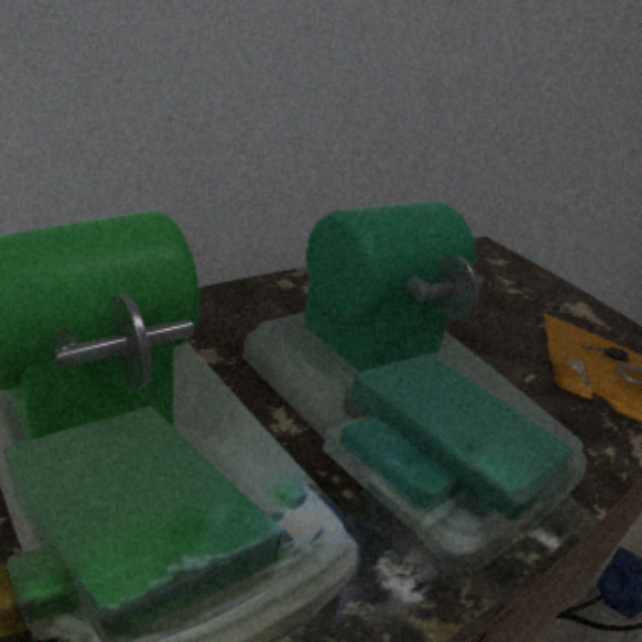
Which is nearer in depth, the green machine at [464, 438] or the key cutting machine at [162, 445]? The key cutting machine.
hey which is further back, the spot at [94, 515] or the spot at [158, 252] The spot at [158, 252].
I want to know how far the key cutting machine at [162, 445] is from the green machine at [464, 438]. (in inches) 8.8 in.
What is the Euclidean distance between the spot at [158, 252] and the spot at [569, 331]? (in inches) 25.5 in.
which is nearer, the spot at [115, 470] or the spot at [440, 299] The spot at [115, 470].
